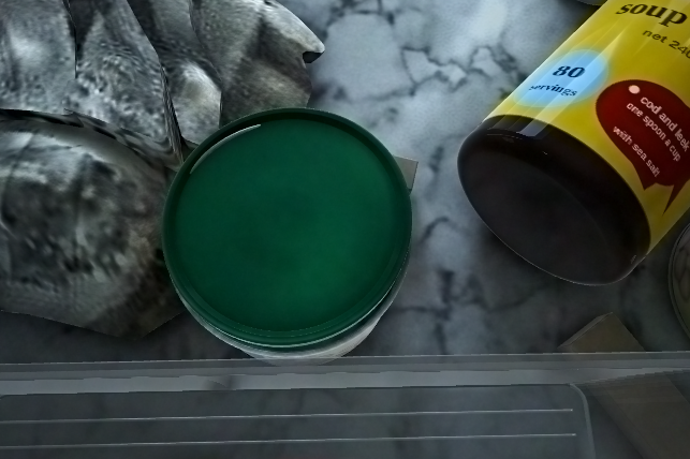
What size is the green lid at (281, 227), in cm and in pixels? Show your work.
Physical span ≈ 8.5 cm
Opposite edges: (161, 227), (412, 227)
Span in the image = 412 - 161 = 251 px
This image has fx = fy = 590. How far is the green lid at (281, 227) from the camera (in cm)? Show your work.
Distance = focal length * physical span / span in the image = 590 * 8.5 / 251 = 20.0 cm
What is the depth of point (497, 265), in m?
0.27
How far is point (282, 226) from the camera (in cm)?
20.1
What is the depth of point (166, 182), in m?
0.23
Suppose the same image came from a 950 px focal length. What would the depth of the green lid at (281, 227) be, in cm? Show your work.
Distance = focal length * physical span / span in the image = 950 * 8.5 / 251 = 32.2 cm
